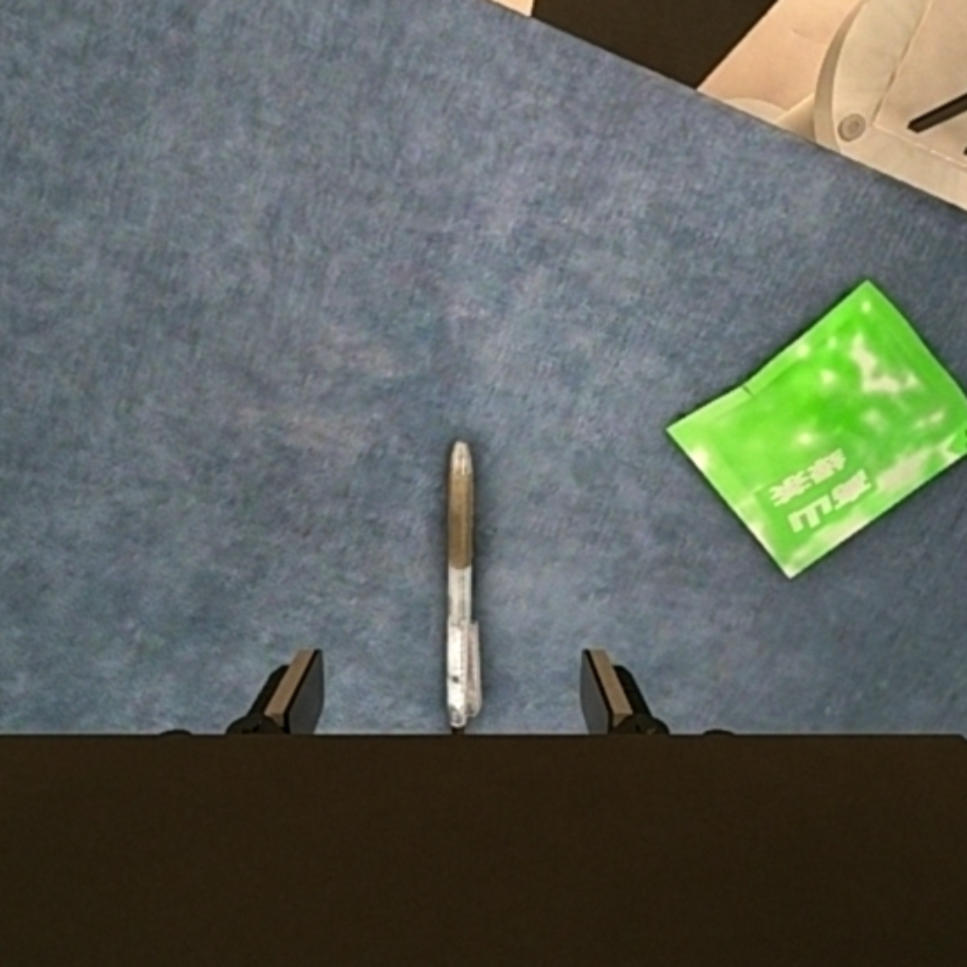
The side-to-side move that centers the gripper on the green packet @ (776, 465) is 137mm to the right.
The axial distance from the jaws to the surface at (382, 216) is 69mm.
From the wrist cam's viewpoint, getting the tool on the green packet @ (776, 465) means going up.
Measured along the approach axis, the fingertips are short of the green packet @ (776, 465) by 63mm.
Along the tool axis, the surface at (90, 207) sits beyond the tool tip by 68mm.
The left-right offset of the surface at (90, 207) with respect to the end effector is 145mm to the left.
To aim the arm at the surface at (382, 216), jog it 29mm to the left and 157mm up.
